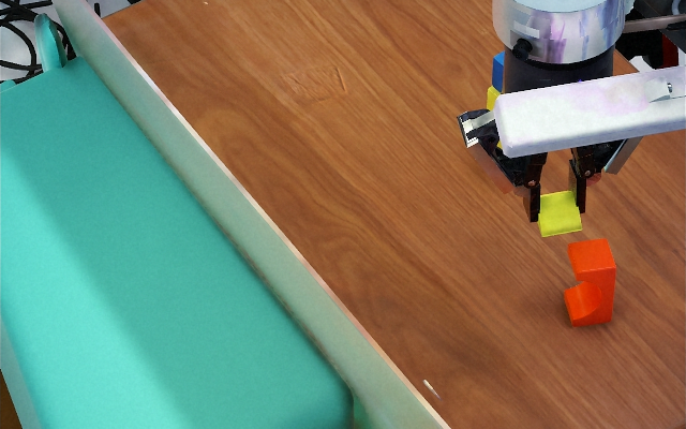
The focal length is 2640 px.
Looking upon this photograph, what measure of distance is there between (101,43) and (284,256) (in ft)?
0.853

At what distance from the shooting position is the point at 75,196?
198.7 centimetres

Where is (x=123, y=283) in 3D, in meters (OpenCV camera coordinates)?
(-0.161, 0.051, 1.935)

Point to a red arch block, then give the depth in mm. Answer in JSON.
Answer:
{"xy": [596, 265], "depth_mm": 1873}

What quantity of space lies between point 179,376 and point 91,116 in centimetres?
26.0

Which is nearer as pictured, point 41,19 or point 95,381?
point 95,381

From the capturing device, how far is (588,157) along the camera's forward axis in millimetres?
1838

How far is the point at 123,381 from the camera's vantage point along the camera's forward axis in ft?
6.164

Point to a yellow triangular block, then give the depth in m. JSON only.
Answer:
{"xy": [553, 208], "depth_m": 1.874}

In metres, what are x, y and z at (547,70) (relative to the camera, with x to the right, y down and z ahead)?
(0.135, -0.095, 1.742)

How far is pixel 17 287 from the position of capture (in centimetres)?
192.9

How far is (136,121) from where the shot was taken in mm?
2036

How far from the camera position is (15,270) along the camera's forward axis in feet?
6.361

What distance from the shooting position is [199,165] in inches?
74.24

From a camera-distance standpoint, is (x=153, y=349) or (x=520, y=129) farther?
(x=153, y=349)

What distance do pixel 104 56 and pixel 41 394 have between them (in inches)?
10.60

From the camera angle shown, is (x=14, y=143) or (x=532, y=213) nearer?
(x=532, y=213)

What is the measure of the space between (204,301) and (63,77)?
24.9cm

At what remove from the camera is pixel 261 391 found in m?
1.876
